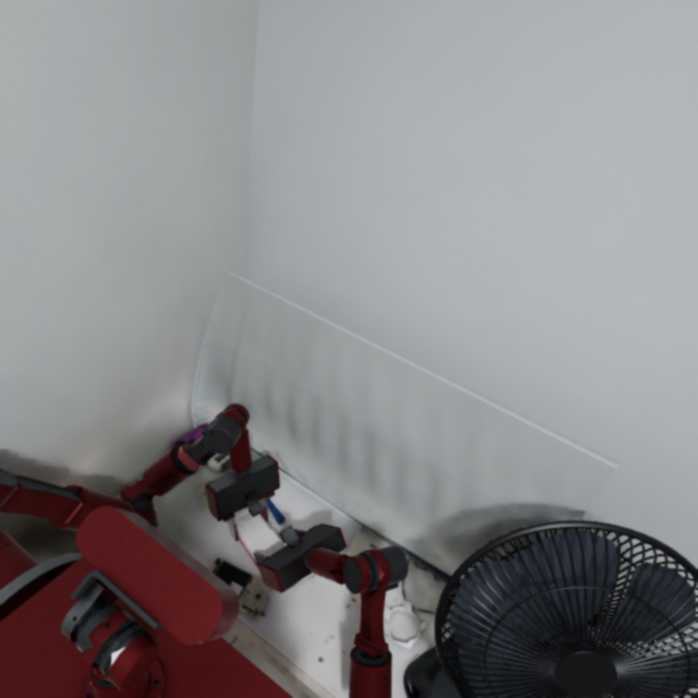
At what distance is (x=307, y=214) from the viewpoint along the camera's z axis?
102.7 centimetres

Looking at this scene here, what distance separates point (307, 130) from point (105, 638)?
3.012 ft

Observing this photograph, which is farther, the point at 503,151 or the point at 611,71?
the point at 503,151

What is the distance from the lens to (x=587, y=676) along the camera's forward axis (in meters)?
0.637

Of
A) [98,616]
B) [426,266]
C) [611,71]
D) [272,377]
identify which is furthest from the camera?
[272,377]

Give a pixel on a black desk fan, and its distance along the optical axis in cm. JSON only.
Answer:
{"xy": [494, 618], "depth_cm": 69.9}

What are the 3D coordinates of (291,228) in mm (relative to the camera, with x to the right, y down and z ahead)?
(-138, -290, 1066)

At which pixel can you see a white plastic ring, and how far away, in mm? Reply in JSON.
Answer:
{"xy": [386, 613], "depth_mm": 1006}

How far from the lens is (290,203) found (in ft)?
3.405

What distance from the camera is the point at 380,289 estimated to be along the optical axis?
1010mm

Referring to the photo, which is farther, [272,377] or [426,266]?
[272,377]

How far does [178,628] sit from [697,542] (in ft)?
3.269

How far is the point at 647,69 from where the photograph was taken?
0.636 metres

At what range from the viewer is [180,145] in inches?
33.99

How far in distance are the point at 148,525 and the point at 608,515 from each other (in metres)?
0.938

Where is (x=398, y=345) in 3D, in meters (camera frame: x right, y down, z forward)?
(0.117, -0.009, 1.047)

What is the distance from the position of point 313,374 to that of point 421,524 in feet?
1.393

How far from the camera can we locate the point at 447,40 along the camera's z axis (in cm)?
74.6

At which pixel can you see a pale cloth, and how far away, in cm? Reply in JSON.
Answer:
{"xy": [392, 431], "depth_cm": 93.9}

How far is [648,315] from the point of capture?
76.1 centimetres
